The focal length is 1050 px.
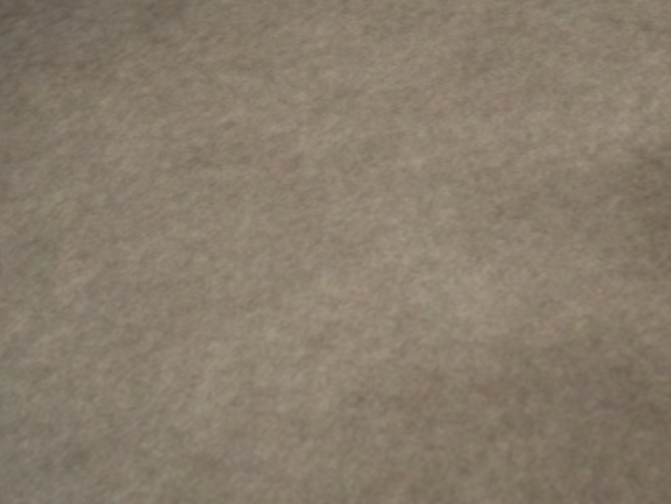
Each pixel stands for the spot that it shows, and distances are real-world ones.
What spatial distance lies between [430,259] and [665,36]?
629 mm

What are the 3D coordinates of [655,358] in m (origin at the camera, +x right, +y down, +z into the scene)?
(0.414, 0.139, 1.323)

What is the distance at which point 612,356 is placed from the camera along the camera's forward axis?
134.5cm

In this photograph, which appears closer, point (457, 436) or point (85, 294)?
point (457, 436)

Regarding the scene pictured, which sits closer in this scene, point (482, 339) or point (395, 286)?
point (482, 339)

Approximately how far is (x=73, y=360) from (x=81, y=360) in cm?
1.4

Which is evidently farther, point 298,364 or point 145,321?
point 145,321

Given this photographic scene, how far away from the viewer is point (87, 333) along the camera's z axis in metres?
1.653

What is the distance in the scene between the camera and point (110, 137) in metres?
2.006

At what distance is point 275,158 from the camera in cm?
183.0

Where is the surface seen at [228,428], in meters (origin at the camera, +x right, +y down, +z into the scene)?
(-0.138, 0.233, 1.449)

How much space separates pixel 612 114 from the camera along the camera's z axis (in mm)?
1671

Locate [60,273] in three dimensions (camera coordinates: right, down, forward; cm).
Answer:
(-43.4, 3.2, 176.9)

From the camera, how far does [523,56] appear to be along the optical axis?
6.052ft

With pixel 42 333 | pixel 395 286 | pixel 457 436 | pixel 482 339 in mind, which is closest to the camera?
pixel 457 436

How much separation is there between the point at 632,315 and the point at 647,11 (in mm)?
721

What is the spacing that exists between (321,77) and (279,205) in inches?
13.49

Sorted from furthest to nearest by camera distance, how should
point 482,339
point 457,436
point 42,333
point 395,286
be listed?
point 42,333 → point 395,286 → point 482,339 → point 457,436

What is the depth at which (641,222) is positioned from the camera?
1491mm

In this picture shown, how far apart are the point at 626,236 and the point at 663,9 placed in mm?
579

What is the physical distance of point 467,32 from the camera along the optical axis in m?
1.944

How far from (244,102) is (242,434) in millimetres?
750

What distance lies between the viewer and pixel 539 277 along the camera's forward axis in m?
1.473
